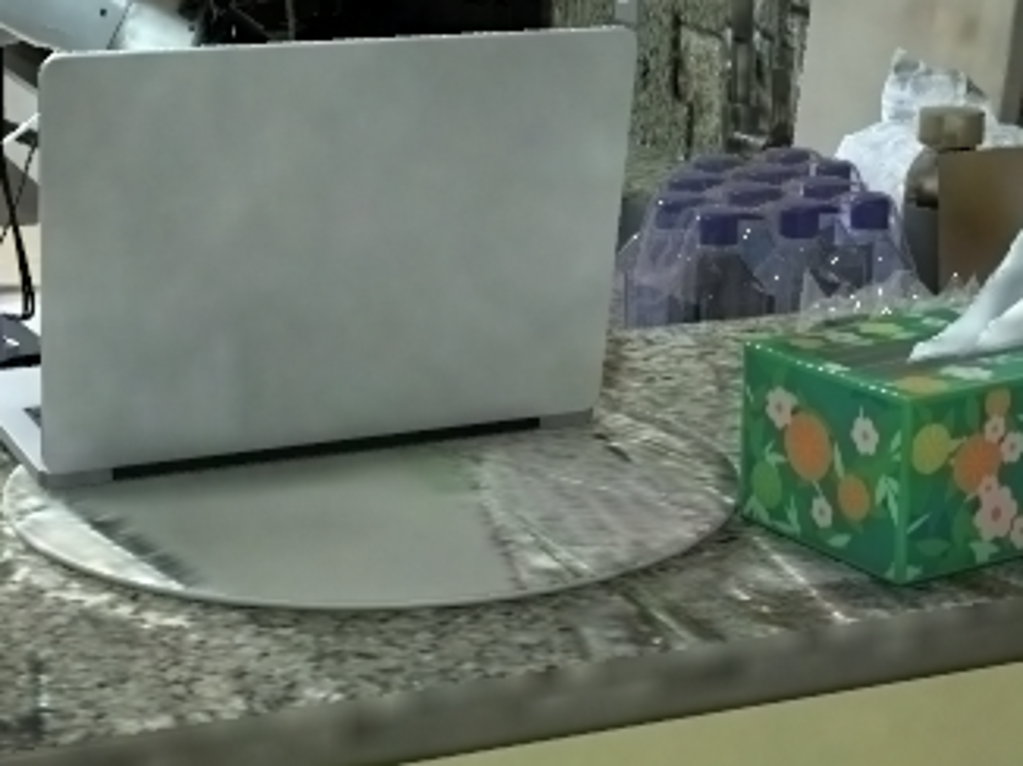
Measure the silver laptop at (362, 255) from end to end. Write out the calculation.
True size ≈ 31.0 cm
Endpoints: (41, 271), (617, 243)
Apparent size = sqrt((617 - 41)^2 + (271 - 243)^2) = 577 px
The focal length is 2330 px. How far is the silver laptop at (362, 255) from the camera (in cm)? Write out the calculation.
Depth = focal length * true size / apparent size = 2330 * 31.0 / 577 = 125.2 cm
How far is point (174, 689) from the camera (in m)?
0.958
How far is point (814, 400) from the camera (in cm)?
110.1
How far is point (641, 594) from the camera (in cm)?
106.5
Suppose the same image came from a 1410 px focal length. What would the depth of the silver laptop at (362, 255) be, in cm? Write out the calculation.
Depth = focal length * true size / apparent size = 1410 * 31.0 / 577 = 75.8 cm
